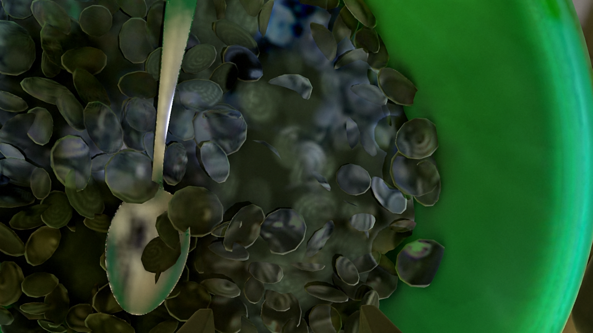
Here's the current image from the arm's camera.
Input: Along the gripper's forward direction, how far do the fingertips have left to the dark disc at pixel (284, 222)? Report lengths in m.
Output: 0.143 metres
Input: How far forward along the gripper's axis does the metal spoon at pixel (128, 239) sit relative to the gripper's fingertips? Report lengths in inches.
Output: 5.3 inches
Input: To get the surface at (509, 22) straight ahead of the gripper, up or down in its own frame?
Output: Up
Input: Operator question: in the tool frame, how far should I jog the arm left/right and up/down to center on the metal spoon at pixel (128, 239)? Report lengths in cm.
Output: Left 7.5 centimetres, down 6.4 centimetres
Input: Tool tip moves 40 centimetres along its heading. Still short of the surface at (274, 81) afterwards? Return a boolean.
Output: False
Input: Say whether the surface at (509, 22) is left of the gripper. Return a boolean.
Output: False
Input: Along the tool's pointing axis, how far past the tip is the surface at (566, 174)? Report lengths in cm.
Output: 7.7 centimetres
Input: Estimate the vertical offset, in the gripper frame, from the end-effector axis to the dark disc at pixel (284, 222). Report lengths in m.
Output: Down 0.062 metres
